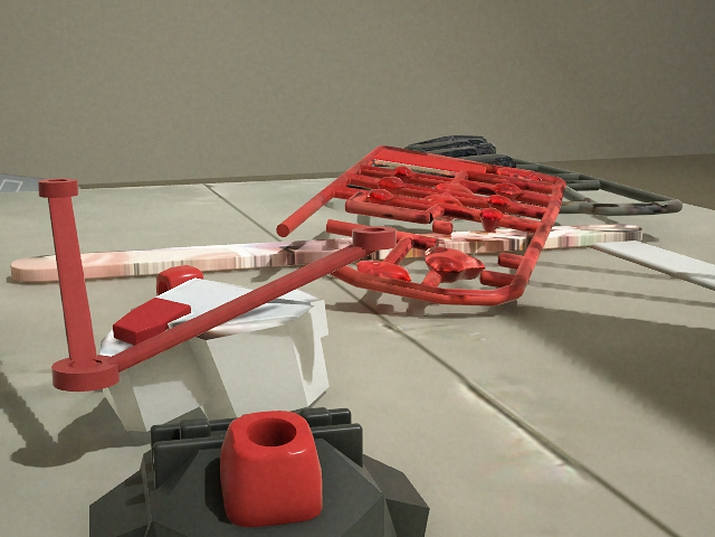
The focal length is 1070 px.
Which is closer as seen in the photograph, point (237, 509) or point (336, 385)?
point (237, 509)

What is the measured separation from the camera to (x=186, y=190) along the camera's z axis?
0.354 metres

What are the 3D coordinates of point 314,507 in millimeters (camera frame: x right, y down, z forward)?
(-3, 18, 80)

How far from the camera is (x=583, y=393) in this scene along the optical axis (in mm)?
142

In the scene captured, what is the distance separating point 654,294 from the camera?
199 millimetres

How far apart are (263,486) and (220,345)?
0.151ft

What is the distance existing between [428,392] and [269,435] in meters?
0.064

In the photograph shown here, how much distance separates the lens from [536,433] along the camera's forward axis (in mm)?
128

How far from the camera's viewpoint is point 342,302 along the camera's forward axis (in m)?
0.195

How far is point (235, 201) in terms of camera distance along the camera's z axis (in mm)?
327

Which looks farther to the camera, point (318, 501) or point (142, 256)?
point (142, 256)

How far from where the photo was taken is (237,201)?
32.7 cm

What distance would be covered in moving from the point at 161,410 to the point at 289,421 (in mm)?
46

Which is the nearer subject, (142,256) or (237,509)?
(237,509)

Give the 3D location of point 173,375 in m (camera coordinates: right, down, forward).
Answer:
(-0.021, 0.012, 0.123)

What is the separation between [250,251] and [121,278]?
28 mm

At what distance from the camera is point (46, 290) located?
0.681ft
